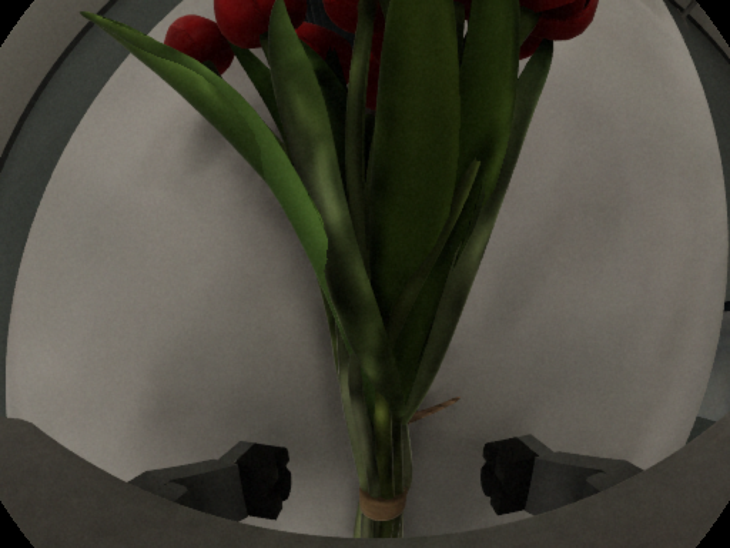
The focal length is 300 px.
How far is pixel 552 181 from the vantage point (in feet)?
0.432

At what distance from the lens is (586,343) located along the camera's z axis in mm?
120

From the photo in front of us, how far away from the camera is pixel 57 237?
147 millimetres

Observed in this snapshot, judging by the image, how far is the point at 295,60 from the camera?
0.064 m

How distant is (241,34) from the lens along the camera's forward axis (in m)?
0.066

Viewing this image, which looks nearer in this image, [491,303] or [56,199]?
[491,303]

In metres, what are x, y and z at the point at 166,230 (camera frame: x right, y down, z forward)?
(-0.112, -0.024, 0.139)

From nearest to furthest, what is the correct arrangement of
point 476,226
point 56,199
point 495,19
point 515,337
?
point 495,19 → point 476,226 → point 515,337 → point 56,199

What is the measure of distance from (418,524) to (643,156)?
27.3 centimetres

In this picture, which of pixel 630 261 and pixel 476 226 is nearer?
pixel 476 226

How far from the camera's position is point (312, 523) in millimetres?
115

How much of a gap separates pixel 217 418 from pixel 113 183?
17.1 cm

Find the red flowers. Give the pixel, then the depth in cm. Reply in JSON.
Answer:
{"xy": [441, 96], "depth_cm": 4.6}

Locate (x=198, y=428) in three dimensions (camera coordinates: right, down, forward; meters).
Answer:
(-0.088, 0.082, 0.124)

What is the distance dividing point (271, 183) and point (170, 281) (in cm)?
10.3

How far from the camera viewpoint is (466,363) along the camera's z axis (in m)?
0.123

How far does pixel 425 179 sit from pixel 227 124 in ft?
0.196

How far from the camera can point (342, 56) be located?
96 millimetres
